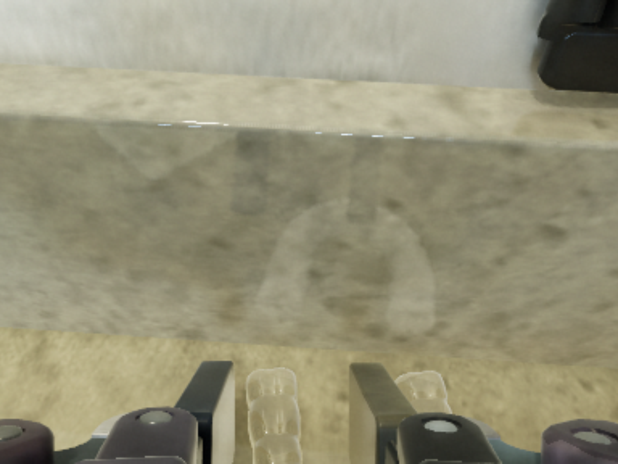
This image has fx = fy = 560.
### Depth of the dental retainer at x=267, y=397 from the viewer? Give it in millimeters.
about 141 millimeters

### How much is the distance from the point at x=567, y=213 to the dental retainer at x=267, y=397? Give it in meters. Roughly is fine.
about 0.08 meters

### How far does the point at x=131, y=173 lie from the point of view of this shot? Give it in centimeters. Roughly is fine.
about 11 centimeters

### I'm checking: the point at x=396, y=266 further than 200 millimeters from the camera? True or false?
false

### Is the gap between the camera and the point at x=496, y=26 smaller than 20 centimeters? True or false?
true

